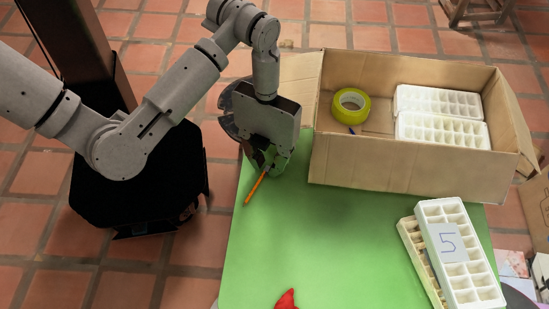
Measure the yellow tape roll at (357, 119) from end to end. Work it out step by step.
Actual size ≈ 10.8 cm
Endpoints: (333, 101), (369, 110)
Apparent size = √((369 − 333)² + (110 − 101)²) = 37 px
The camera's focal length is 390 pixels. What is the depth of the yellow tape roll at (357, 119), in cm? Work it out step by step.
Distance = focal length × actual size ÷ apparent size = 390 × 10.8 ÷ 37 = 113.8 cm
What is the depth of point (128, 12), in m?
2.54
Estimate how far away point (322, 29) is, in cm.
247.8
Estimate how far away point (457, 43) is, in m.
2.42
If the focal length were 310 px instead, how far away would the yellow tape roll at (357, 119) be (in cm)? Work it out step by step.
Distance = focal length × actual size ÷ apparent size = 310 × 10.8 ÷ 37 = 90.5 cm
